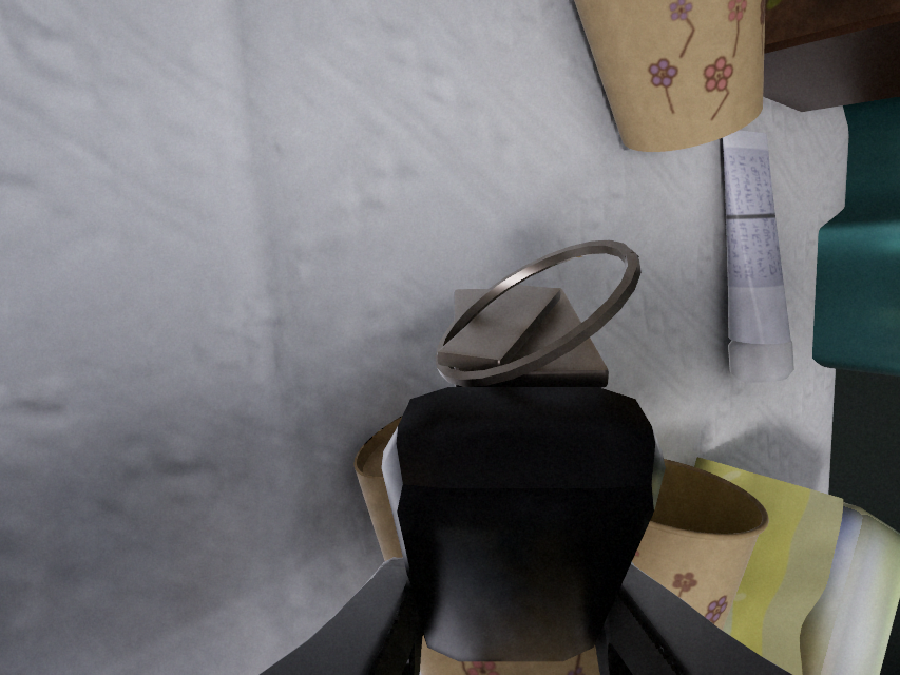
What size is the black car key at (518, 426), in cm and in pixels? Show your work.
Physical span ≈ 5.6 cm
Endpoints: (500, 280), (547, 661)
Apparent span = √((547 - 500)² + (661 - 280)²) = 384 px
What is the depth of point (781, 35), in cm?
25.4
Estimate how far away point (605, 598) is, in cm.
8.2
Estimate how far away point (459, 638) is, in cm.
9.1
